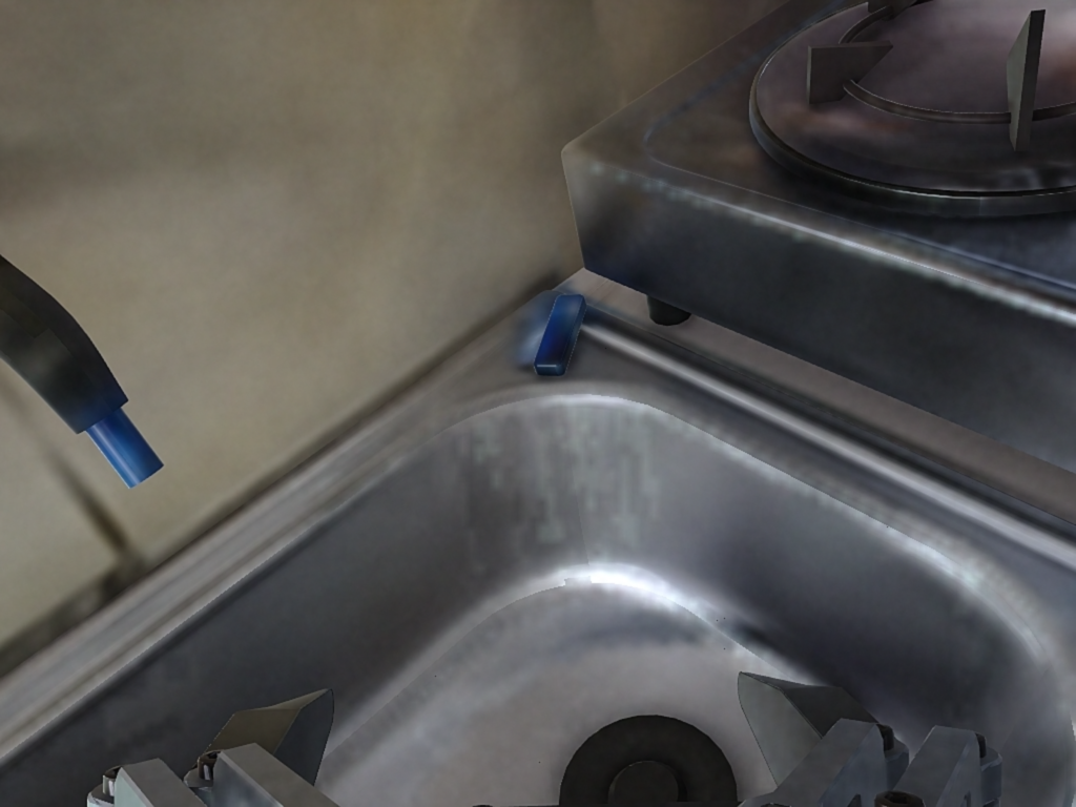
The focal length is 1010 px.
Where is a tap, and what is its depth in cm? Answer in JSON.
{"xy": [59, 372], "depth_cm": 30.2}
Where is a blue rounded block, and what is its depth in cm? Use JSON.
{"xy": [562, 324], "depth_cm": 57.8}
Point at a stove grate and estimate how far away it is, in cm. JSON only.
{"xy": [840, 64], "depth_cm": 46.9}
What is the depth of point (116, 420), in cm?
31.4
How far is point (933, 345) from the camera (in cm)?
41.1
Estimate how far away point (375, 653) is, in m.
0.570
